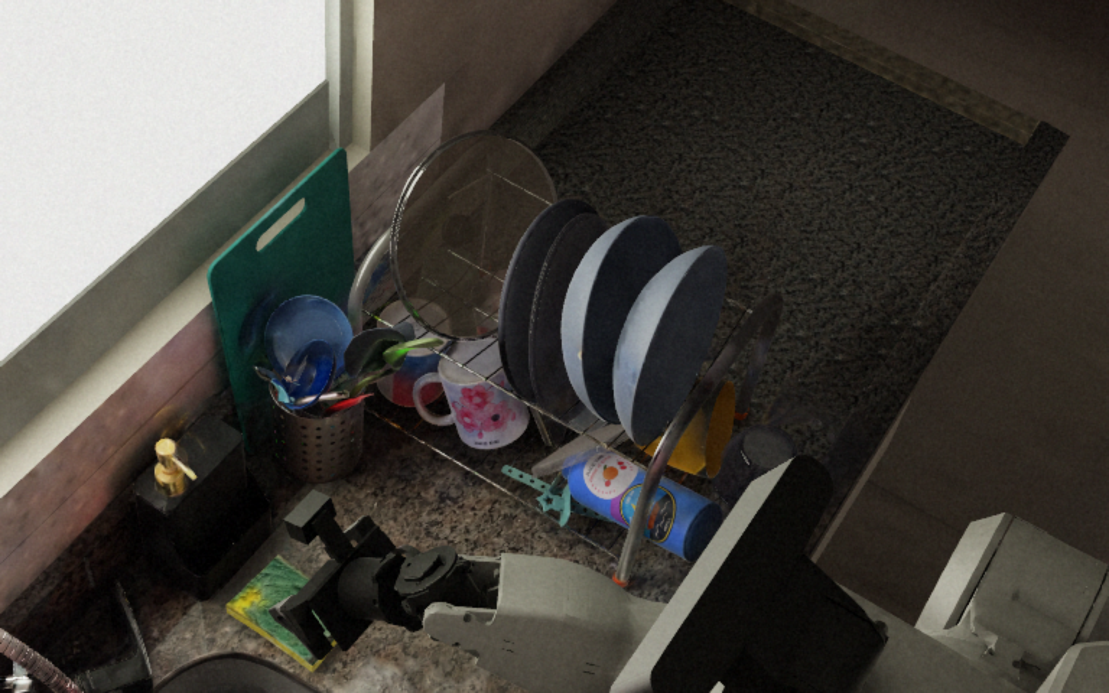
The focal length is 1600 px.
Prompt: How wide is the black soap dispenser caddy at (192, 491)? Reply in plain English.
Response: The black soap dispenser caddy at (192, 491) measures 0.15m across.

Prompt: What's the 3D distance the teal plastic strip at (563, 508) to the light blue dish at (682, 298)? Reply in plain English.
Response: Measured in 3D, the distance from the teal plastic strip at (563, 508) to the light blue dish at (682, 298) is 0.26m.

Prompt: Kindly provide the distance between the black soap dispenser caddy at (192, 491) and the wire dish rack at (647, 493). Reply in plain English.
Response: The vector from the black soap dispenser caddy at (192, 491) to the wire dish rack at (647, 493) has a length of 0.44m.

